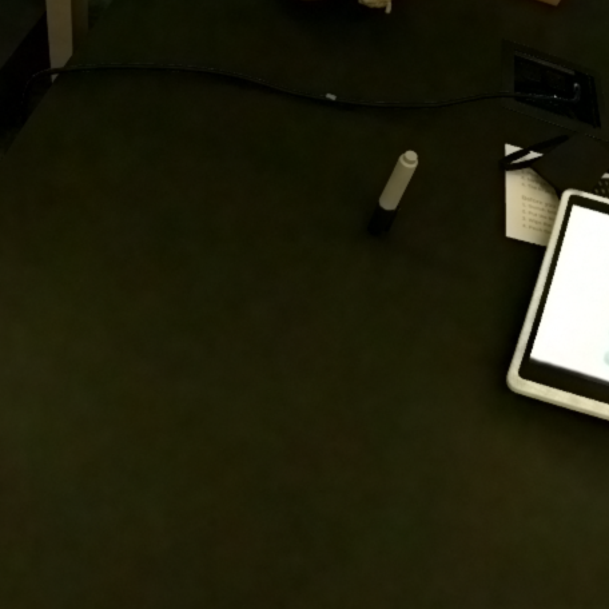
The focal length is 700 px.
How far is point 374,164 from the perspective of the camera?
76.3 cm

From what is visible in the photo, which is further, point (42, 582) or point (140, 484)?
point (140, 484)

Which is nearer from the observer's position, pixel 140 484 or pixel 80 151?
pixel 140 484

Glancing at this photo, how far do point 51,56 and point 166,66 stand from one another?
2.554 feet

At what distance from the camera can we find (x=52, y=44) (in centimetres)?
135.5

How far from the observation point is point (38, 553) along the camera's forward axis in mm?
504

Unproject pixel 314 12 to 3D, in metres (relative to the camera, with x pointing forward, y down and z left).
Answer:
(0.886, -0.390, -0.009)

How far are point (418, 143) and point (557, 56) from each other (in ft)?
1.08

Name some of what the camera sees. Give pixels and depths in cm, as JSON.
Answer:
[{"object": "black cable", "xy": [538, 98], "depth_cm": 79.7}]

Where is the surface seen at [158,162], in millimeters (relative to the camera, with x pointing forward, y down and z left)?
(712, -144, 154)

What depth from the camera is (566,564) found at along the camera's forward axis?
56.6cm

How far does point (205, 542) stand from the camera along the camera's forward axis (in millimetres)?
534

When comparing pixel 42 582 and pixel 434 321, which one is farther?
pixel 434 321

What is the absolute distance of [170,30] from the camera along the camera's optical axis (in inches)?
32.23

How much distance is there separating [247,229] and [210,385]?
0.17 metres

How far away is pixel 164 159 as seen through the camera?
71.6 centimetres

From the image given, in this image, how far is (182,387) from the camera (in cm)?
59.7

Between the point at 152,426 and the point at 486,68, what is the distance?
0.65 m
